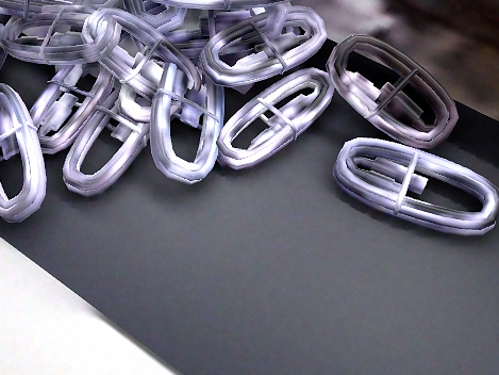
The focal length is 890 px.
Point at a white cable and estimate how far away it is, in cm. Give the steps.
Position in the image: (385, 175)
Endpoints: (337, 159), (497, 215)
Apparent size = √((497 − 337)² + (215 − 159)²) = 170 px
Real size ≈ 7.2 cm
Depth = focal length × real size / apparent size = 890 × 7.2 / 170 = 37.7 cm
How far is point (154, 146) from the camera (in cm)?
40.7
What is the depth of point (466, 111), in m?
0.432
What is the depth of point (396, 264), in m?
0.384
